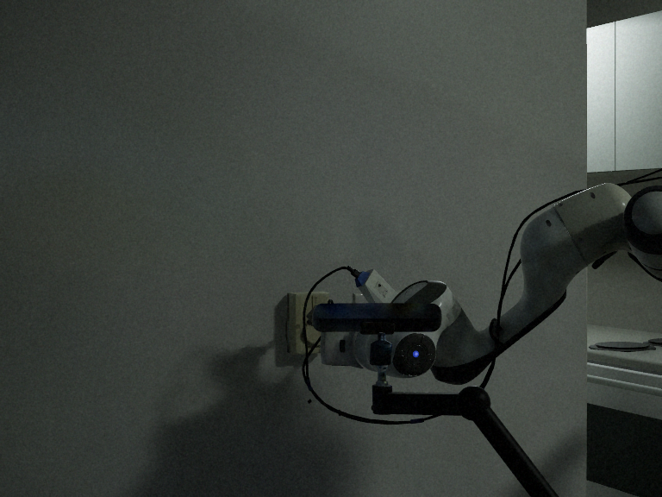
Prompt: Determine whether pixel 558,359 is positioned farther from the camera than pixel 226,40.
Response: yes

Prompt: I want to know how far pixel 467,359 is from pixel 464,6. Measure in metres.
Response: 0.80m

Prompt: What depth would a depth sensor at the camera report for pixel 387,101, in metres?
Response: 2.24m

Prompt: Is pixel 467,359 more than 0.8m from where the picture was taken?
Response: yes

Prompt: What distance is there between pixel 478,153 and pixel 558,359, in metres?
Response: 0.48m

